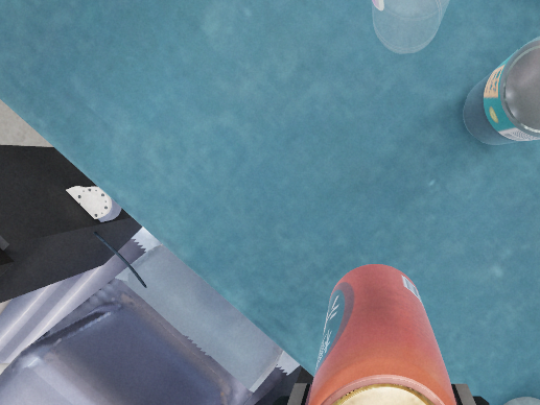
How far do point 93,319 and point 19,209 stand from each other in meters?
0.149

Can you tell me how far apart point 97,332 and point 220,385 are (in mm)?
176

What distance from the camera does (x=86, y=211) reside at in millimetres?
710

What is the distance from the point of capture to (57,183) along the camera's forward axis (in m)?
0.714

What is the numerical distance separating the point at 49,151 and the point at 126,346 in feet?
1.020

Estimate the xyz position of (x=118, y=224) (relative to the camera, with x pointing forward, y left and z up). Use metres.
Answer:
(0.773, 0.213, -0.036)

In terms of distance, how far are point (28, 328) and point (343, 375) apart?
0.939 m

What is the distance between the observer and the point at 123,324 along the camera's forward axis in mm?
649

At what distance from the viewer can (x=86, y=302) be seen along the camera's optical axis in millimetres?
685

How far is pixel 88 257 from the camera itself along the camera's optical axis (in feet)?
2.627

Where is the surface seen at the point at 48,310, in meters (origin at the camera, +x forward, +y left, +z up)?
(0.957, 0.384, -0.199)

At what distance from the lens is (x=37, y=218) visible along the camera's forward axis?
2.040 feet

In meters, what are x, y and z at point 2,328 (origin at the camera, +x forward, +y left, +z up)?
(0.964, 0.461, -0.229)

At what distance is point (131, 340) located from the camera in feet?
2.070

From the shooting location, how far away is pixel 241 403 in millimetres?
674

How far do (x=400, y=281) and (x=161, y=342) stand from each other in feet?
1.588

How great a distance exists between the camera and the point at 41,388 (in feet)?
1.729
